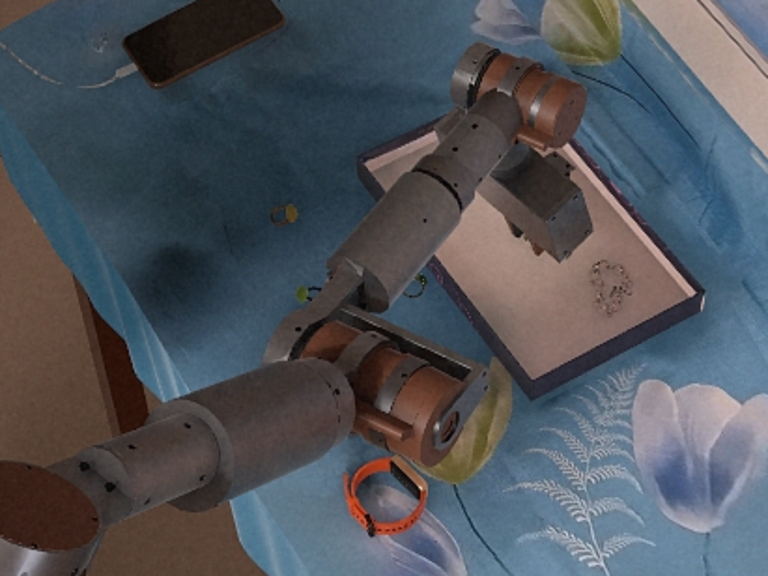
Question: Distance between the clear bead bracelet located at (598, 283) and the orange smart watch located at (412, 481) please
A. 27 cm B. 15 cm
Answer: A.

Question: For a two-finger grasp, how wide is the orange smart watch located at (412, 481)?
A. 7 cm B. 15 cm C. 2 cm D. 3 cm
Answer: A.

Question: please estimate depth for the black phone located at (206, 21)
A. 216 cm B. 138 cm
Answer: A.

